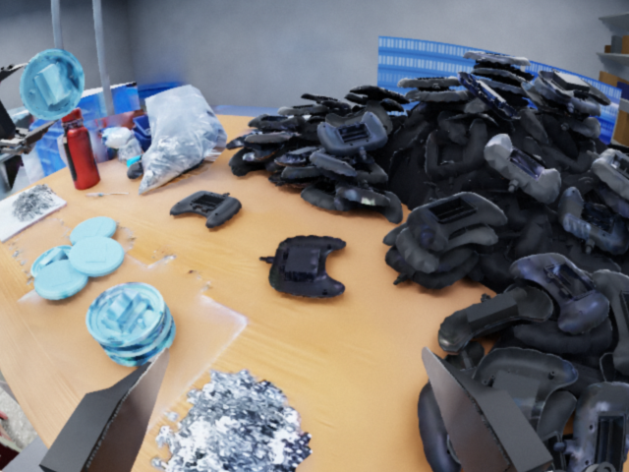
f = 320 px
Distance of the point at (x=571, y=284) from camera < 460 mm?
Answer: Yes
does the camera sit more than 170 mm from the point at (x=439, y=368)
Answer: No
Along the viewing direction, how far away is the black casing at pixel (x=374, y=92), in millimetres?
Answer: 584 mm
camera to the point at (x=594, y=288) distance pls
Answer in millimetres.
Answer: 246 mm
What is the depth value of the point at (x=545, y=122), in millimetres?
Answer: 378 mm
